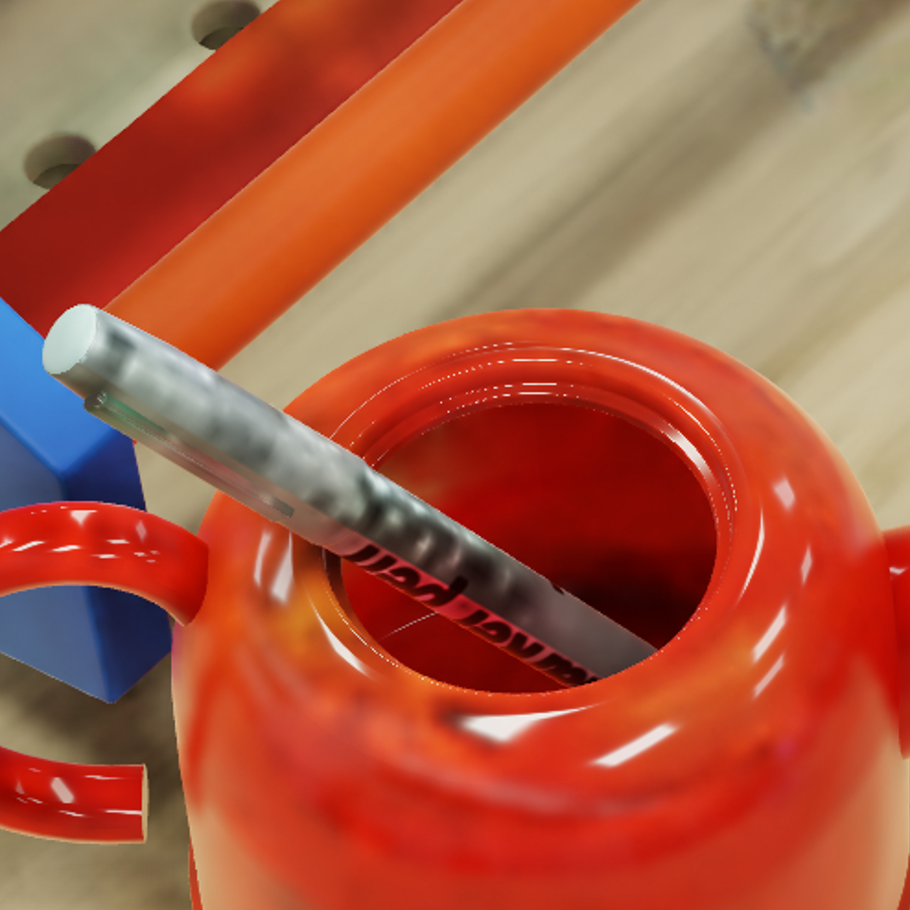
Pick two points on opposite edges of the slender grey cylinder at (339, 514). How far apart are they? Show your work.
Real span: about 1.2 cm
Endpoints: (321, 545), (368, 465)
Apparent span = sqrt((368 - 321)^2 + (545 - 465)^2) = 93 px
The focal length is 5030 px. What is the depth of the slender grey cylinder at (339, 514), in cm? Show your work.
Distance = focal length * real span / apparent span = 5030 * 1.2 / 93 = 64.9 cm
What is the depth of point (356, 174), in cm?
74.5
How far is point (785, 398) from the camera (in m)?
0.698
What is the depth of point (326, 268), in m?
0.745
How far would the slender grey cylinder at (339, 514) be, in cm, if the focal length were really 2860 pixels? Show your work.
Distance = focal length * real span / apparent span = 2860 * 1.2 / 93 = 36.9 cm
